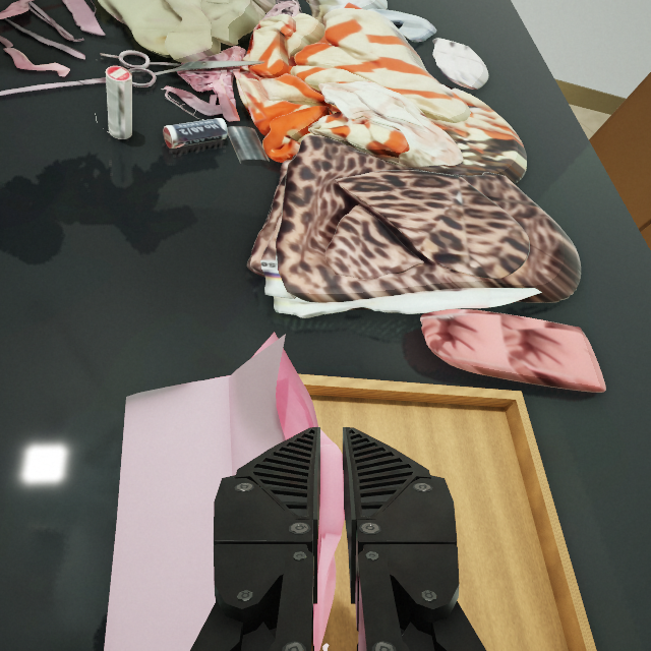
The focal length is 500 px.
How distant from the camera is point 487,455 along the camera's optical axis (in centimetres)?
39.6

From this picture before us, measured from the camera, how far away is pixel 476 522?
36.4cm

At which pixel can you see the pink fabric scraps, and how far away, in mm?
(203, 78), 532 mm

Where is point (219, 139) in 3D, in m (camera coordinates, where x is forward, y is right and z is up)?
(0.490, -0.104, 0.182)

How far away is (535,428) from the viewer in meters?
0.435

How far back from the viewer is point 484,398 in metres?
0.405

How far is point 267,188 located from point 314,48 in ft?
0.723

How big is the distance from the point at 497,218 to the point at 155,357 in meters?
0.355

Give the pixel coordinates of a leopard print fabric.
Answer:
(365, 206)

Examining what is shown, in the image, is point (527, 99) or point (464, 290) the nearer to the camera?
point (464, 290)

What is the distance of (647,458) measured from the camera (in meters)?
0.458

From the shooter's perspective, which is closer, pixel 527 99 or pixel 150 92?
pixel 150 92

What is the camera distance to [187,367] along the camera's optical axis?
364mm

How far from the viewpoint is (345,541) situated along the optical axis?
0.328 metres

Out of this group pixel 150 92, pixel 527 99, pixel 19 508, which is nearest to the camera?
pixel 19 508

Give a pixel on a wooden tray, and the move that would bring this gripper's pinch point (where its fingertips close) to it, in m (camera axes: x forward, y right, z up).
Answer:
(343, 387), offset (0.173, 0.011, 0.008)

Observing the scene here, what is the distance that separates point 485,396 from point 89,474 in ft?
0.963

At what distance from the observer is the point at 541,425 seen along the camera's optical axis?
0.439m

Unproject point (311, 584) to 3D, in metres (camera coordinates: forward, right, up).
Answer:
(0.104, -0.003, -0.054)

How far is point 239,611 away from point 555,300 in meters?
0.492
